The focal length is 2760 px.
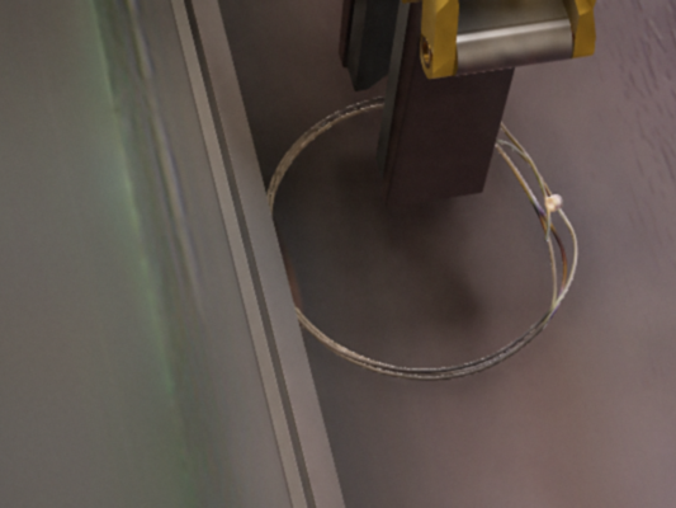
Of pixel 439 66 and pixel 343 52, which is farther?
pixel 343 52

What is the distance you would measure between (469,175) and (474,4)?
0.08 meters

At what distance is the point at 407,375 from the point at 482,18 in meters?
0.10

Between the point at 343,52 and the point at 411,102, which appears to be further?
the point at 343,52

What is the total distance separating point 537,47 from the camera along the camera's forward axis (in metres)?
0.51

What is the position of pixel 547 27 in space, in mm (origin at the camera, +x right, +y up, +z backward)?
(38, 42, -506)

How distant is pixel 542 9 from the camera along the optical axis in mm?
508

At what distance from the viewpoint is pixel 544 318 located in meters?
0.58

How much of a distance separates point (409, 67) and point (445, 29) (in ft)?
0.15

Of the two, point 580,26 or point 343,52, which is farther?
point 343,52

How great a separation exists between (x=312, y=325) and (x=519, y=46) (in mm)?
99

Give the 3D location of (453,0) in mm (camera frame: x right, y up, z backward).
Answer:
(21, 45, -492)

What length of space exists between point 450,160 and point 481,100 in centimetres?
2.1

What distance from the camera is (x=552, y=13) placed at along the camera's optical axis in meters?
0.51

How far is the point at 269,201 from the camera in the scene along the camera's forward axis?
1.955 ft

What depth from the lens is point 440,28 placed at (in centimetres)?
49.6

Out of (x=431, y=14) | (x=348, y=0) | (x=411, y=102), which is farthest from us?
(x=348, y=0)

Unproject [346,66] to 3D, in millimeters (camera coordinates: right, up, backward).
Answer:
(2, 41, -602)

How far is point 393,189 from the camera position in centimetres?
57.6

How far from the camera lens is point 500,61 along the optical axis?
0.51 metres

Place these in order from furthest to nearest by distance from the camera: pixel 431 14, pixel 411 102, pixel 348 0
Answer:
pixel 348 0 > pixel 411 102 > pixel 431 14

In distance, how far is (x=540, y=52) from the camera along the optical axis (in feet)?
1.66
